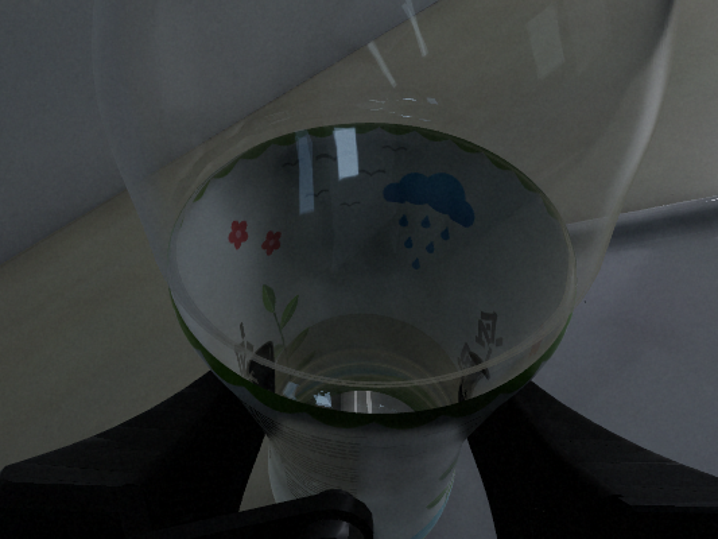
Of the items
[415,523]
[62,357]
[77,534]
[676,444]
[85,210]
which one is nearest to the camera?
[77,534]

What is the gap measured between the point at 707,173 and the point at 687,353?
0.440 feet

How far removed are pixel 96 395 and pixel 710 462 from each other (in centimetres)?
34.2

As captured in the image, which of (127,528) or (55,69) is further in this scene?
(55,69)

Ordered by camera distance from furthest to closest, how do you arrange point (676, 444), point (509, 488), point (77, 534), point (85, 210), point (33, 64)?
point (85, 210), point (33, 64), point (676, 444), point (509, 488), point (77, 534)

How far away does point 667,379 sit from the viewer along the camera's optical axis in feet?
0.61

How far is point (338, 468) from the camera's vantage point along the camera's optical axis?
0.07 metres

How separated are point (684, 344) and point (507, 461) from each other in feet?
0.54

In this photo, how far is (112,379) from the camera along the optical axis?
0.931 feet

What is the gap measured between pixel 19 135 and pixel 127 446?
1.387 feet

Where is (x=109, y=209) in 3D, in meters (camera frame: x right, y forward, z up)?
(-0.254, 0.420, 0.061)

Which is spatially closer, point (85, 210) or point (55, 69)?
point (55, 69)

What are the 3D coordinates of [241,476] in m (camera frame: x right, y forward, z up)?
(-0.028, 0.099, -0.050)

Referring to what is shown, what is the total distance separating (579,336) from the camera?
0.21 meters

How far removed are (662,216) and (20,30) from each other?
47.9 centimetres

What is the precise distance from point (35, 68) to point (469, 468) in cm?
44.2

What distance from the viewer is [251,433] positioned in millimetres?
102

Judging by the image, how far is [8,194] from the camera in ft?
1.26

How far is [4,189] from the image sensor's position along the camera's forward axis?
0.38 meters

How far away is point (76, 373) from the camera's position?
0.30 meters

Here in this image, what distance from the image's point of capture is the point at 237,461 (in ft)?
0.31

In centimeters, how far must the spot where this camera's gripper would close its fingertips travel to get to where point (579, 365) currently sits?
13.5

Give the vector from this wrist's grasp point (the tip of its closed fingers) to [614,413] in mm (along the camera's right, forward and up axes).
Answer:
(115, 62, -37)

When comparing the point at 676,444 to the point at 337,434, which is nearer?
the point at 337,434

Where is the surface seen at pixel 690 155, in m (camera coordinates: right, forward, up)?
(0.219, 0.264, 0.075)

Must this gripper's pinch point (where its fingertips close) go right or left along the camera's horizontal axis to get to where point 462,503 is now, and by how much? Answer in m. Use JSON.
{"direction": "right", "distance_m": 0.044}

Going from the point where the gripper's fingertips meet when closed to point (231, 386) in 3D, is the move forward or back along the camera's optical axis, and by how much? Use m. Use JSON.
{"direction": "back", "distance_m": 0.070}
